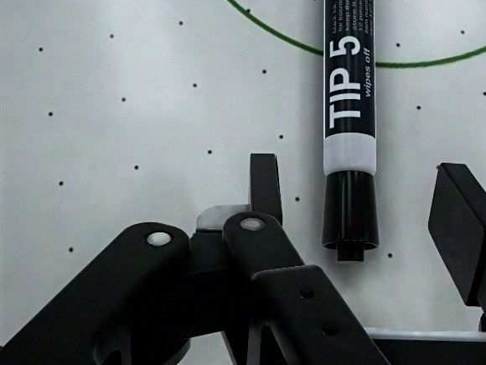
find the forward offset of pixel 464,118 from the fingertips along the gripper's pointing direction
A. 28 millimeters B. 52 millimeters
B
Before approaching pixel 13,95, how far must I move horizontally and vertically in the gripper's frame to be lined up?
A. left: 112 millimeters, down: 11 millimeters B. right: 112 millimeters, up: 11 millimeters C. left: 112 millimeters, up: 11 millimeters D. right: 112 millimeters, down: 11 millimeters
C
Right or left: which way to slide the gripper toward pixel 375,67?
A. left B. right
B
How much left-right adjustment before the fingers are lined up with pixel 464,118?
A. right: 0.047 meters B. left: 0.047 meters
A
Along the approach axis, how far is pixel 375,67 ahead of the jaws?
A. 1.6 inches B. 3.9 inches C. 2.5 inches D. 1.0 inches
C
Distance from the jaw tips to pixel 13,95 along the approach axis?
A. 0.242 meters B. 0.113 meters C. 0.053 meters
C
